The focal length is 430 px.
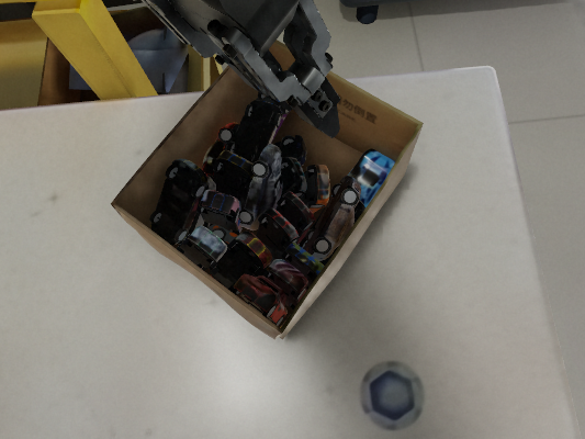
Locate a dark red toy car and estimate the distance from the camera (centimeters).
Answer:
[290,281], 28.5 centimeters

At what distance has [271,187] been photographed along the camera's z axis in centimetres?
31.2

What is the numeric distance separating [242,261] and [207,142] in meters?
0.108

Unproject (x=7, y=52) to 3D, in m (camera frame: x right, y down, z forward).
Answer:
(-0.512, -0.300, 0.787)

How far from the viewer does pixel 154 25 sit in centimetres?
69.3

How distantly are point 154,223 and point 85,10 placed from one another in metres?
0.167

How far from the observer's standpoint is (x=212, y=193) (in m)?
0.307

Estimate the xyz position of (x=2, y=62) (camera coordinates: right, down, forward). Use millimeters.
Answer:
(-516, -280, 781)

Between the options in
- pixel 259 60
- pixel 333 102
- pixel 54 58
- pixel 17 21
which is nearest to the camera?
pixel 259 60

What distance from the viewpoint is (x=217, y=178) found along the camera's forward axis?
0.332m

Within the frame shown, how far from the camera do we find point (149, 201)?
328 millimetres

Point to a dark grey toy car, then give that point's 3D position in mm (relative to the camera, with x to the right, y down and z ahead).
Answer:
(265, 179), at (-19, -28, 307)

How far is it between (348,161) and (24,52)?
0.713 m

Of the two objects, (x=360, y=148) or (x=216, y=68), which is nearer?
(x=360, y=148)

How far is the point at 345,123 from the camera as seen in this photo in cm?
34.3

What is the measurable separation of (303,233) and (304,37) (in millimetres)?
158

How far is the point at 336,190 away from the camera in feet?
1.076

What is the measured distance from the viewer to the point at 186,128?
0.315m

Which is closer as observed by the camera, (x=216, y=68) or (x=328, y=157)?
(x=328, y=157)
